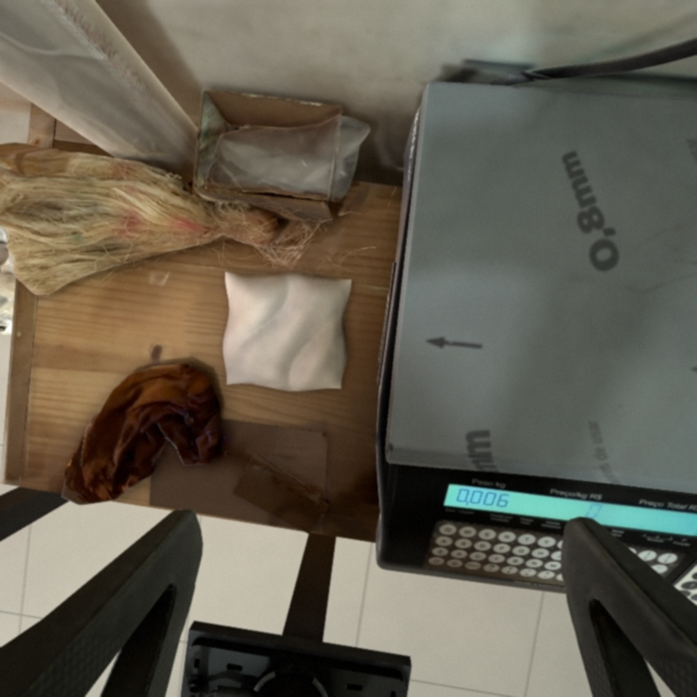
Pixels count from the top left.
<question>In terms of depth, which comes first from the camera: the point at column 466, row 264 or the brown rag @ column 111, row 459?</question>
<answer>the point at column 466, row 264</answer>
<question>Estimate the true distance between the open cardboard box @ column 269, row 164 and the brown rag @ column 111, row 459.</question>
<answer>around 37.3 centimeters</answer>
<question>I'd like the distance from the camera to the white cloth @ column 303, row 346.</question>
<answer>around 47.9 centimeters</answer>
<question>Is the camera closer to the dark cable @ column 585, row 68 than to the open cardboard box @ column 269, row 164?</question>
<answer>yes</answer>
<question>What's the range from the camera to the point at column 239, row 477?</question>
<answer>around 49.4 centimeters</answer>
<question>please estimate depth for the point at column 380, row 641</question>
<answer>around 152.1 centimeters</answer>
